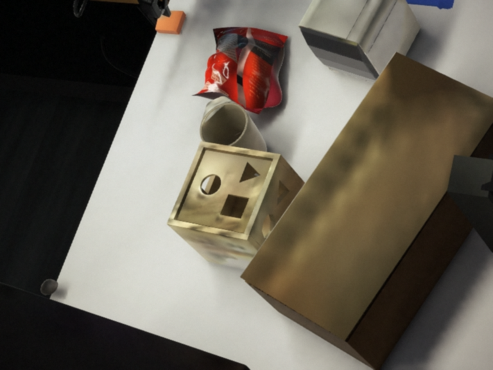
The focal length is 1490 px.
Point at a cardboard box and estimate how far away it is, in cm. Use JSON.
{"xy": [377, 187], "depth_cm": 209.3}
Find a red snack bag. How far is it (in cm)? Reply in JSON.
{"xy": [235, 58], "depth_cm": 237.7}
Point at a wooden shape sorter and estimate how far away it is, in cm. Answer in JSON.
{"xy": [195, 204], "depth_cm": 220.6}
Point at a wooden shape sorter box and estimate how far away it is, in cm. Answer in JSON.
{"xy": [274, 206], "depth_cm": 218.5}
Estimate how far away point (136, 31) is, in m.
3.336
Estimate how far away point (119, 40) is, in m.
3.344
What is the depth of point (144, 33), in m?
3.324
